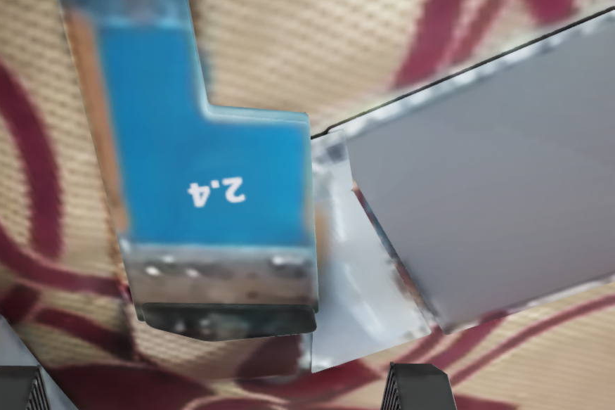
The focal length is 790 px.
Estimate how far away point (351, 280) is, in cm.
17.4
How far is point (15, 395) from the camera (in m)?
0.117
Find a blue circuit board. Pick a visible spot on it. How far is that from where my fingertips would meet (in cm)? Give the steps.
Where the fingertips would meet: at (215, 389), depth ≈ 12.8 cm
Blue circuit board: at (195, 164), depth ≈ 14.7 cm
Ahead = object depth - fingertip depth = 14.7 - 12.8 = 1.9 cm
Right of the fingertips ≈ -0.5 cm
Down from the fingertips ≈ -3.7 cm
Total distance = √(ahead² + right² + down²) = √(1.9² + (-0.5)² + (-3.7)²) = 4.2 cm
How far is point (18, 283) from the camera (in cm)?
17.6
